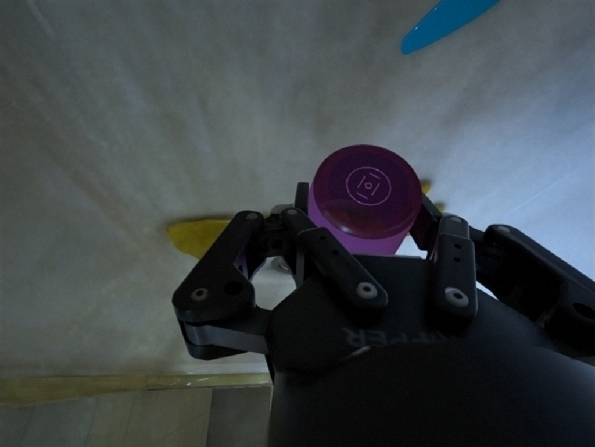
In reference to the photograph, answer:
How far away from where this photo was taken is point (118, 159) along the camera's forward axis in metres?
0.206

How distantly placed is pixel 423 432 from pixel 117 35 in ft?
0.641

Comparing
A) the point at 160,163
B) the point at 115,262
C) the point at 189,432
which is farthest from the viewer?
the point at 189,432

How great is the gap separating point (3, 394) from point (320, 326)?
0.273 meters

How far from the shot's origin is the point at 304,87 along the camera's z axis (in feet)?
0.532

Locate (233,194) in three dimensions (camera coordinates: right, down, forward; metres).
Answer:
(-0.065, -0.030, 0.258)

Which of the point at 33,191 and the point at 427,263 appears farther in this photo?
the point at 33,191

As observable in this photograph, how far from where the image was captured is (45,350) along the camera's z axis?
20.9 cm

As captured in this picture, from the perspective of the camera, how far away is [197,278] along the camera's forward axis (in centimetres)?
8.2

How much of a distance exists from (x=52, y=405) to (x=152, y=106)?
30.7cm

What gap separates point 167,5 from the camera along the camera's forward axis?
0.407 feet

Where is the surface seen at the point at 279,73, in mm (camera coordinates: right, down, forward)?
(-11, -90, 154)

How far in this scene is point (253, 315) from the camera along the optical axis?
81 mm

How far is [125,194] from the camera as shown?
0.768 ft

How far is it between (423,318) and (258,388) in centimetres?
110.6

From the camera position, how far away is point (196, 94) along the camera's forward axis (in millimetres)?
164

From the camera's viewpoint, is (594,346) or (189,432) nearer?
(594,346)

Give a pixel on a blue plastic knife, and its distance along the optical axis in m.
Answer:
(450,11), 0.125 m
